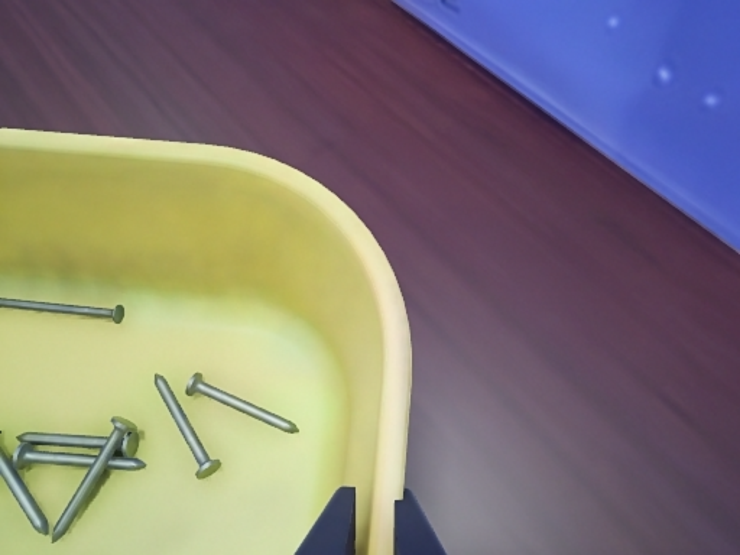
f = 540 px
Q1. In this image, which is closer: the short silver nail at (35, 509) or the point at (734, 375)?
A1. the short silver nail at (35, 509)

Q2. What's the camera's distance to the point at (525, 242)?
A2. 273 mm

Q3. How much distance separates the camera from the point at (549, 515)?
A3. 207 mm

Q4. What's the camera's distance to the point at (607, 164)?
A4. 299 mm

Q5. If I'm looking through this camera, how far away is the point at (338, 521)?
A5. 83 mm

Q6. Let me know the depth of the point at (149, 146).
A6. 126 mm

